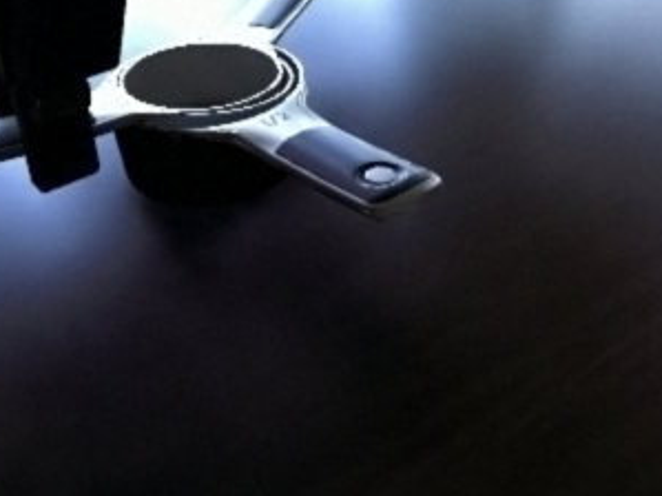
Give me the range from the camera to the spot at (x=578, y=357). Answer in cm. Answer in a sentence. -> The camera sees the spot at (x=578, y=357) at a depth of 25.4 centimeters.
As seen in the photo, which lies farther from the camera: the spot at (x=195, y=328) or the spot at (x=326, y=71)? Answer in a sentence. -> Looking at the spot at (x=195, y=328) and the spot at (x=326, y=71), the one further back is the spot at (x=326, y=71).
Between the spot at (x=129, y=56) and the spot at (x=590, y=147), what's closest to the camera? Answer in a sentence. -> Between the spot at (x=129, y=56) and the spot at (x=590, y=147), the one closer to the camera is the spot at (x=590, y=147).
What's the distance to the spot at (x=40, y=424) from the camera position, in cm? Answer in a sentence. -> The camera is separated from the spot at (x=40, y=424) by 23.4 centimeters.
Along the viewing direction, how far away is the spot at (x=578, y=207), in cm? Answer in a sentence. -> From where the picture was taken, the spot at (x=578, y=207) is about 30.9 centimeters away.
